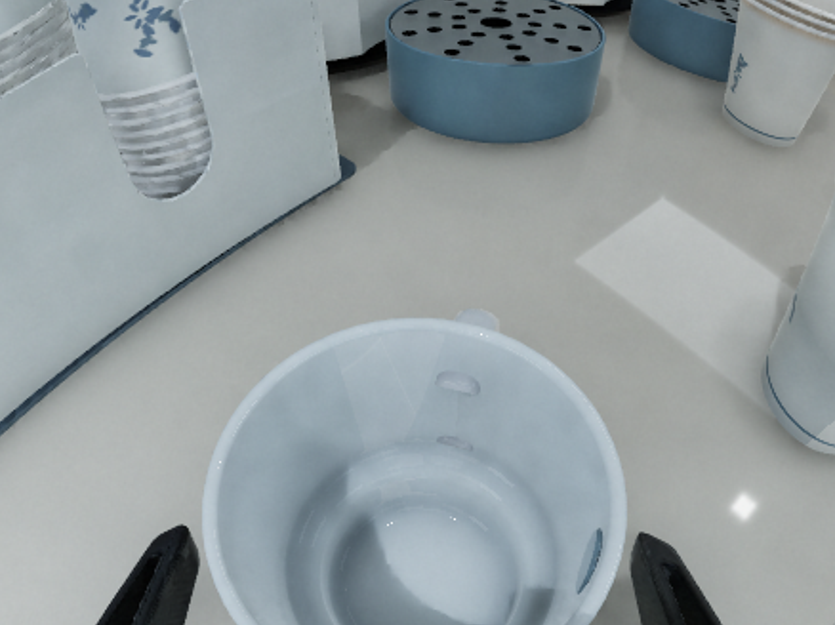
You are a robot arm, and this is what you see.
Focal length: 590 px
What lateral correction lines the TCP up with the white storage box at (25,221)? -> 5.0 inches to the left
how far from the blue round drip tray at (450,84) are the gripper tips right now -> 8.6 inches
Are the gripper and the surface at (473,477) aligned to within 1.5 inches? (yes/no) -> Yes
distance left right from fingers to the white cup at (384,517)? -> 0.4 inches to the left
